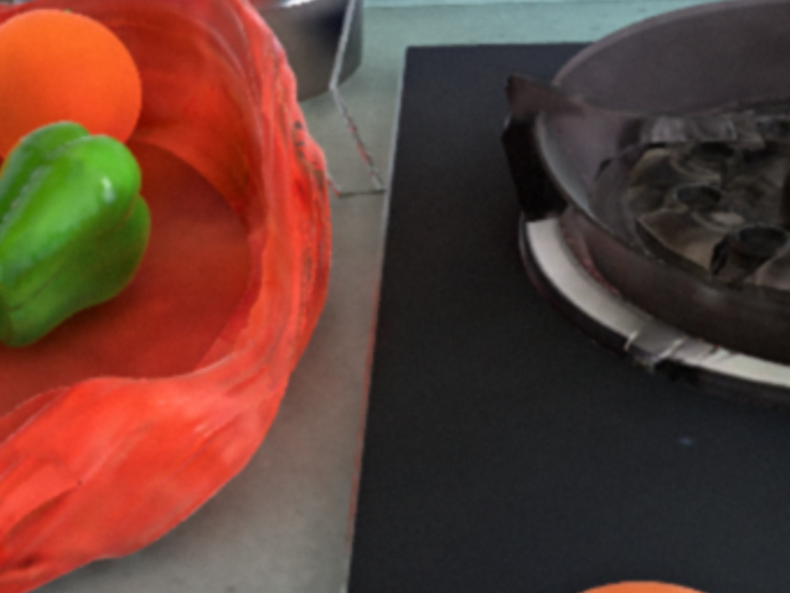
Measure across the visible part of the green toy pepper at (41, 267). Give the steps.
Real size ~ 9.0 cm
Opposite edges: (1, 342), (113, 137)
Size in pixels = sqrt((113 - 1)**2 + (342 - 137)**2) = 234 px
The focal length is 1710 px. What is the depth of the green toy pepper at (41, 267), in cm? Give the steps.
Depth = focal length * real size / size in pixels = 1710 * 9.0 / 234 = 65.8 cm
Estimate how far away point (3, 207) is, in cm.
65.2
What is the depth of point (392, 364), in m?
0.619
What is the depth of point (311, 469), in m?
0.589
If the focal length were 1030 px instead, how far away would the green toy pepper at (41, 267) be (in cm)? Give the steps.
Depth = focal length * real size / size in pixels = 1030 * 9.0 / 234 = 39.6 cm
